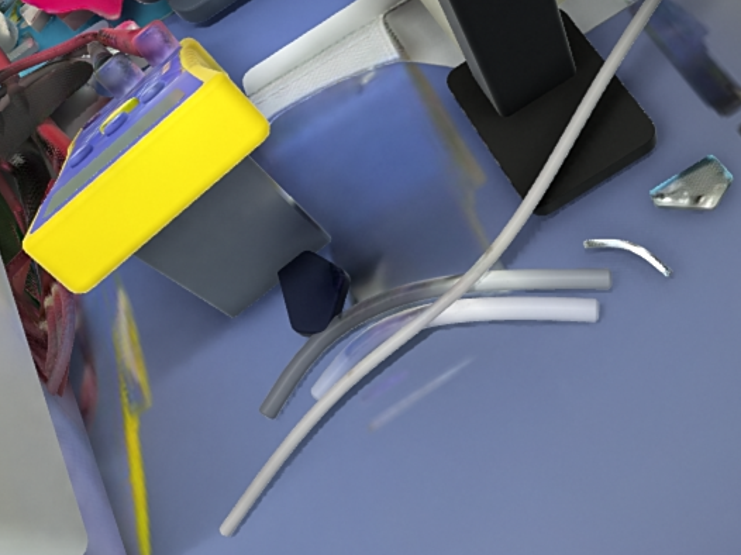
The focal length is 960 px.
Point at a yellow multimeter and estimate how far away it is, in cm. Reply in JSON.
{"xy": [178, 138], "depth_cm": 25.4}
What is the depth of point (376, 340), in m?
0.315
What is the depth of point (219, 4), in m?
0.387
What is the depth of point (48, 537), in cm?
25.4
